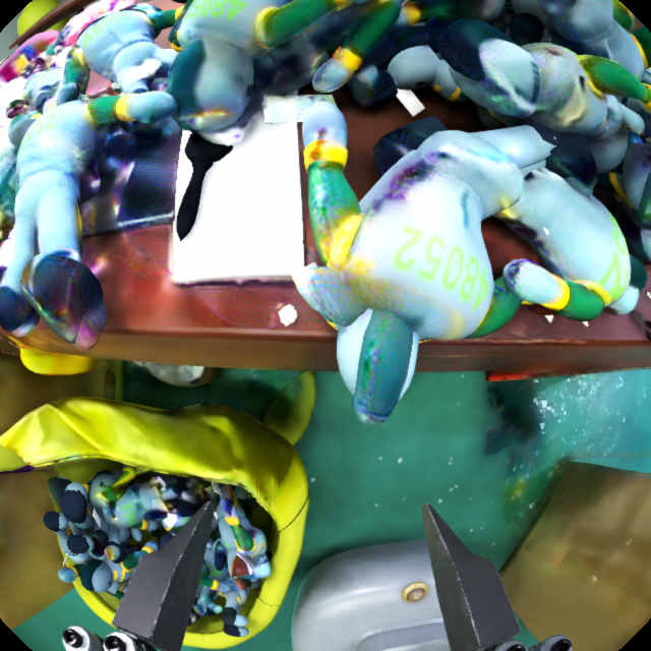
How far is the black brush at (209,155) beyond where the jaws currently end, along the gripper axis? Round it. 17 cm.
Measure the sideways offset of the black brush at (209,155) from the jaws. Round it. Left: 9 cm.
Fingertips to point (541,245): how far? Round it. 22 cm.
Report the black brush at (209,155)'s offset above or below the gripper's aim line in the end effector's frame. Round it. Up: 16 cm.
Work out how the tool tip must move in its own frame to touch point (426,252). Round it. Right: 5 cm, up: 9 cm and forward: 6 cm.
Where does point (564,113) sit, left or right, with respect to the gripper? Right.
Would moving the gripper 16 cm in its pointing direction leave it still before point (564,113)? No.
